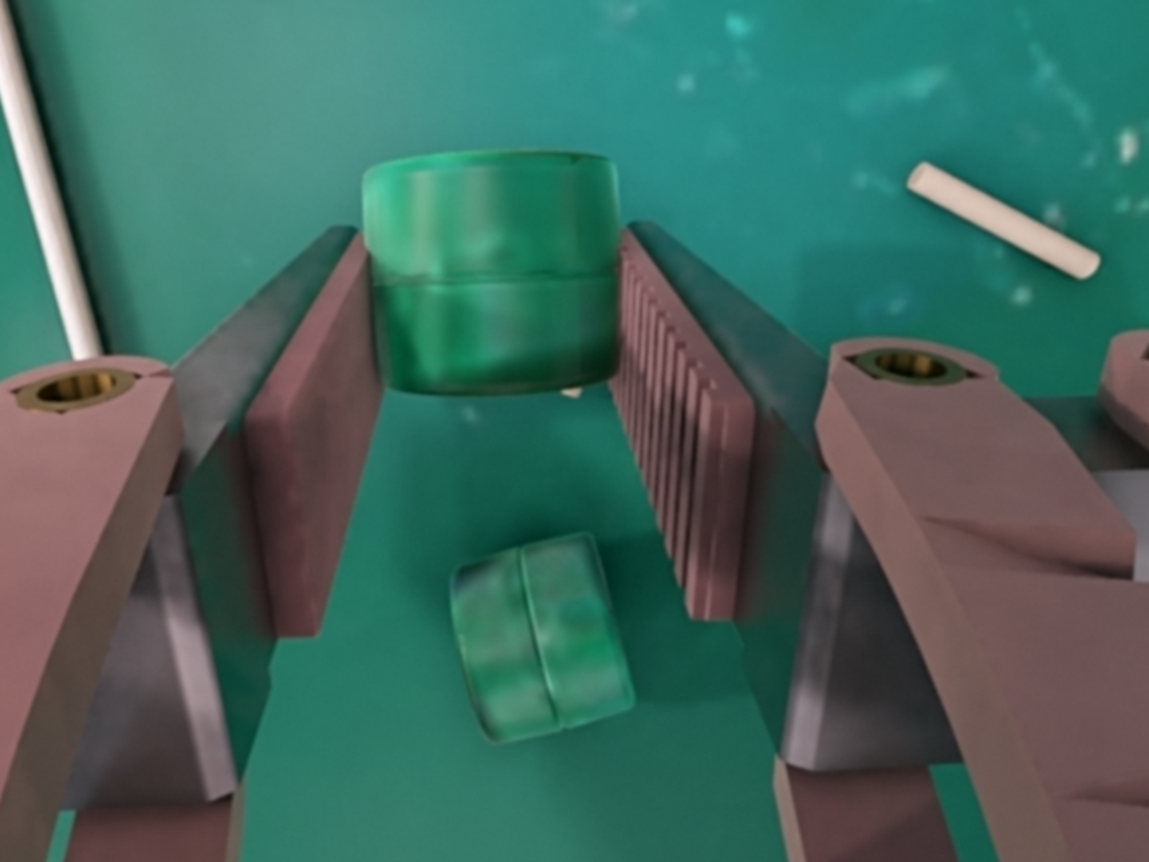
| required jaw opening for the green cylinder seen at (538, 268) (cm) | 2.9 |
